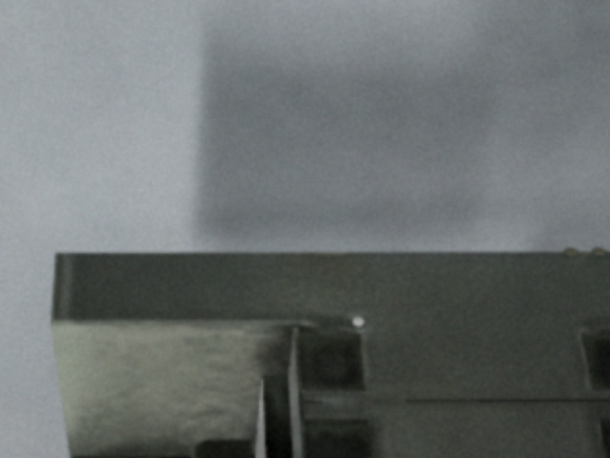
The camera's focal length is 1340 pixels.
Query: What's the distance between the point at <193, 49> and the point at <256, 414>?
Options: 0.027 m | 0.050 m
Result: 0.050 m
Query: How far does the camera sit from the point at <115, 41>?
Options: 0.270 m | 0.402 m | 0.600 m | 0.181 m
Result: 0.181 m
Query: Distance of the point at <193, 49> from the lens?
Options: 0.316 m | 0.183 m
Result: 0.183 m
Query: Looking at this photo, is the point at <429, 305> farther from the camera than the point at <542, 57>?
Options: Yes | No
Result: No
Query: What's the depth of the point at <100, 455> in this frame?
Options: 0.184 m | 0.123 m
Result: 0.184 m
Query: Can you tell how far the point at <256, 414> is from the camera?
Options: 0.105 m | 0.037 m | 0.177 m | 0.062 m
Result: 0.177 m
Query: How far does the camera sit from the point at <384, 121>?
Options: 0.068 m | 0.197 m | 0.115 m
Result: 0.197 m
